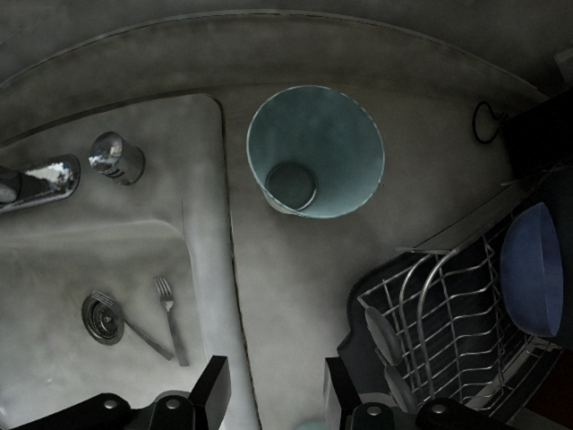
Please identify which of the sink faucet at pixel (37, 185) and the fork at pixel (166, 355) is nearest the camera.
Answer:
the sink faucet
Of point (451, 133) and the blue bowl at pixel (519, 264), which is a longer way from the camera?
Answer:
point (451, 133)
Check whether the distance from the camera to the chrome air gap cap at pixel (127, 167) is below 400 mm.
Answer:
yep
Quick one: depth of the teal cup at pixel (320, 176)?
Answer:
255 mm
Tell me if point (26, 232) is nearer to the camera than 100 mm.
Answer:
nope
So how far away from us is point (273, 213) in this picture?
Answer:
269 mm
